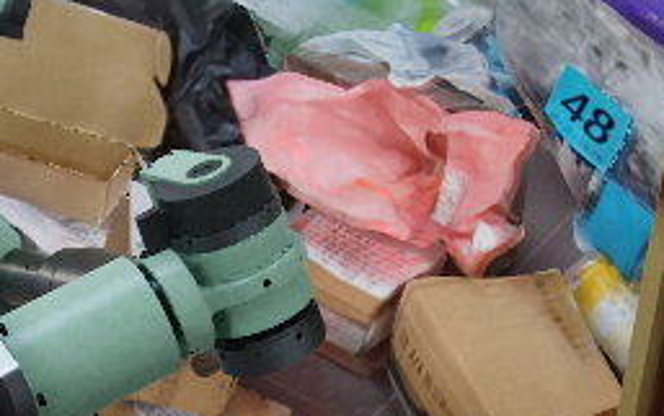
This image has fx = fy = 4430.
The salmon pink plastic bag at (388, 169) appears at a camera distance of 411 centimetres.
In the real scene, the salmon pink plastic bag at (388, 169) and the cardboard box at (507, 396) are separated by 27 centimetres, point to point.
In the real scene, the spot at (251, 311) and the spot at (202, 303) are separated by 4 centimetres, point to point.
The range offset of the spot at (502, 164) beyond the spot at (251, 311) is 81 centimetres.
